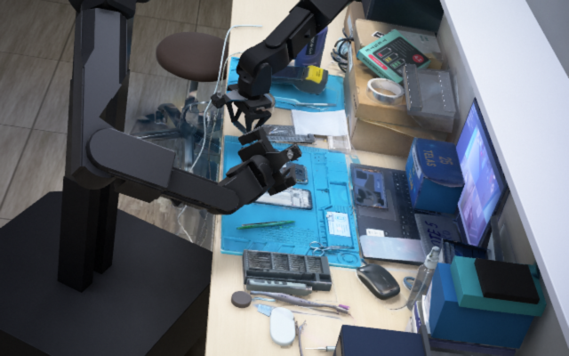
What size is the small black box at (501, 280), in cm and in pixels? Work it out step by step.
Actual size ≈ 10.3 cm
Opposite edges: (478, 277), (535, 285)
Apparent size = √((535 − 478)² + (285 − 277)²) = 58 px
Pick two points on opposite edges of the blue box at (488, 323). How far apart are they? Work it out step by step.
Actual size ≈ 19.2 cm
Opposite edges: (426, 294), (523, 339)
Apparent size = √((523 − 426)² + (339 − 294)²) = 107 px
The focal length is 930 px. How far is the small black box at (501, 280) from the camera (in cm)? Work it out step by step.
Distance from the camera = focal length × actual size / apparent size = 930 × 10.3 / 58 = 165.2 cm
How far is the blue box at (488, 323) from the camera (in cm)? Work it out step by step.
Distance from the camera = focal length × actual size / apparent size = 930 × 19.2 / 107 = 166.9 cm
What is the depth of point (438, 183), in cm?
213.2
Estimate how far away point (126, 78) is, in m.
2.268
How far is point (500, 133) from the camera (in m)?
1.465
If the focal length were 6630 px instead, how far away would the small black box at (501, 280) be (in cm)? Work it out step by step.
Distance from the camera = focal length × actual size / apparent size = 6630 × 10.3 / 58 = 1177.4 cm
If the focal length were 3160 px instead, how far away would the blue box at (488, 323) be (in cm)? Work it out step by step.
Distance from the camera = focal length × actual size / apparent size = 3160 × 19.2 / 107 = 567.0 cm
